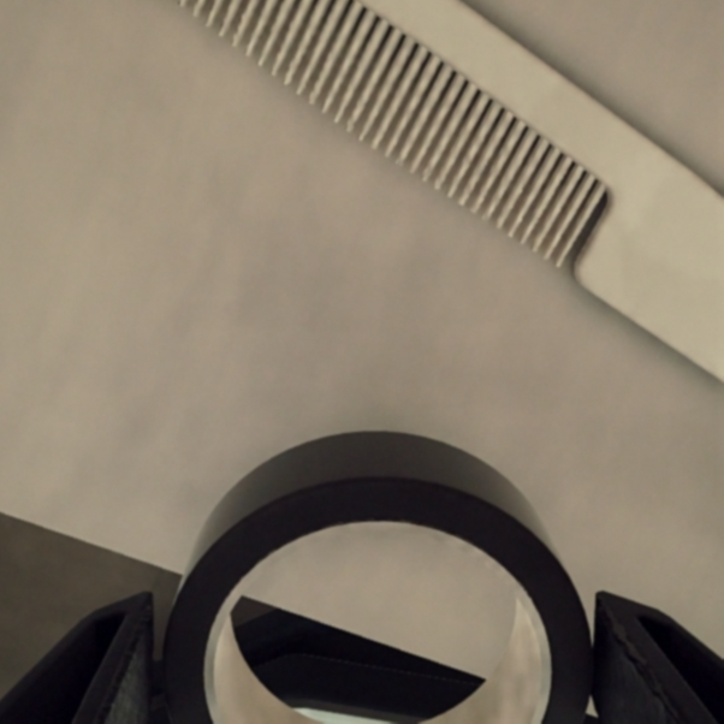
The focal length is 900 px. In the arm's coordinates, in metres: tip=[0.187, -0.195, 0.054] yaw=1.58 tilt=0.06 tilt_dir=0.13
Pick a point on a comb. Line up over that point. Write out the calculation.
Comb: pixel (660, 224)
Where the gripper would land: (361, 450)
Error right in the image ≈ 0.051 m
Error up in the image ≈ 0.045 m
Image right, in the arm's axes = (cos(yaw), sin(yaw)) = (cos(1.58), sin(1.58)) = (-0.009, 1.000)
Image up, in the arm's axes = (-sin(yaw), cos(yaw)) = (-1.000, -0.009)
Move = error right × image right + error up × image up = 0.051 × (-0.009, 1.000) + 0.045 × (-1.000, -0.009) = (-0.045, 0.051) m
Goal = tip + move = (0.187, -0.195) + (-0.045, 0.051) = (0.142, -0.144) m
Distance to move = √((-0.045)² + 0.051²) = 0.068 m
Lined up before the move (within 0.02 m)? 0.068 ≥ 0.02, so no
